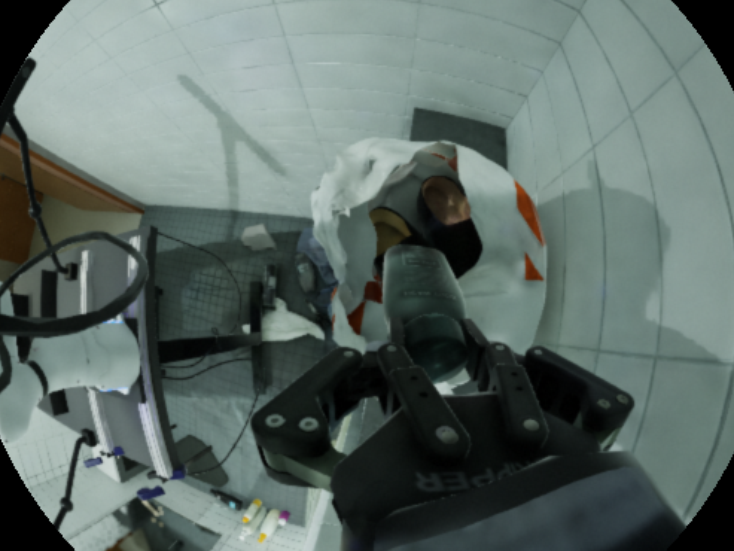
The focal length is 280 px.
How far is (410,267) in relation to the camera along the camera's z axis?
20.6 centimetres

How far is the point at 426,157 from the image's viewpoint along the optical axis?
0.363 metres

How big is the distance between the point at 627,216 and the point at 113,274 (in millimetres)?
955

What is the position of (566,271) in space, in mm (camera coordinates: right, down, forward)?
(239, -4, 276)

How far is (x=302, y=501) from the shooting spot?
48.66 inches

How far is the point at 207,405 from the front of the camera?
4.367 ft

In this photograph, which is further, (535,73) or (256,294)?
(256,294)

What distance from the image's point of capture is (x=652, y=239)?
14.2cm

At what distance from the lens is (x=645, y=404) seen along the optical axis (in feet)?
0.393

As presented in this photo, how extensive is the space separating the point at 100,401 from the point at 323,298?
108.1 cm

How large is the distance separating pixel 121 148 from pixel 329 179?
46.24 inches

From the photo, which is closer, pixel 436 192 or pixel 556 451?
pixel 556 451

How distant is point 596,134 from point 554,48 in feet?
0.692

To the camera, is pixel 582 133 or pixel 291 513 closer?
pixel 582 133

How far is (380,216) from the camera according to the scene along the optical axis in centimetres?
41.7

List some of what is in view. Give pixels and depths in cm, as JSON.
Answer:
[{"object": "white towel", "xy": [285, 325], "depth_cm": 137.3}, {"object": "bottle", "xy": [426, 273], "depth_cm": 19.9}]

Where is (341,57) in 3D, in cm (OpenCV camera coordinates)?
(-4.8, -40.1, 40.4)

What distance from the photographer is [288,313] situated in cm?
137.5
